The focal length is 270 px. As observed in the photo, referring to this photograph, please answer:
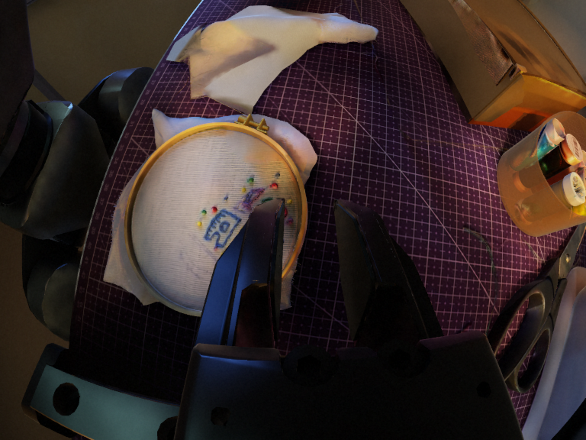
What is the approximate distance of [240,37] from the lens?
173 millimetres

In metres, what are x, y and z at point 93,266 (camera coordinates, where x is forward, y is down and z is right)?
(0.138, 0.029, -0.127)

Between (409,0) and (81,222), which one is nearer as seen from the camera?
(409,0)

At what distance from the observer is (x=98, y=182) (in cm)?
22.4

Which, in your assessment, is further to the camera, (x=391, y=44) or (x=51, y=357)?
(x=391, y=44)

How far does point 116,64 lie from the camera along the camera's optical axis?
0.661 m

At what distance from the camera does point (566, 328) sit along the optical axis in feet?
0.358

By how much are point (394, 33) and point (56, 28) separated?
3.191 ft

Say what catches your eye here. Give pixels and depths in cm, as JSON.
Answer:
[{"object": "black handled scissors", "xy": [553, 276], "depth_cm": 12.2}, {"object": "translucent plastic tub", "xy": [516, 189], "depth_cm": 13.0}, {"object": "thread spool", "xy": [559, 160], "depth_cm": 10.4}]

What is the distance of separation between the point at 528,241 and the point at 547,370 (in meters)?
0.098

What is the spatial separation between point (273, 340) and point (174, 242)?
85 mm

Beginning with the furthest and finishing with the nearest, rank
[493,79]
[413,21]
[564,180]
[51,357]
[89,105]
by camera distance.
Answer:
[89,105] → [413,21] → [493,79] → [564,180] → [51,357]

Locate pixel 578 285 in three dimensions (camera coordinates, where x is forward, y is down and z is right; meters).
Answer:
(0.118, 0.049, 0.217)

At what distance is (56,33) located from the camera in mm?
476

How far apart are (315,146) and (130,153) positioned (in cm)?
12.3

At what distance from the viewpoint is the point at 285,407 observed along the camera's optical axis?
0.79 inches

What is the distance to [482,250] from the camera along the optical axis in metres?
0.140

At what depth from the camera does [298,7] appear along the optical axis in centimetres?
19.7
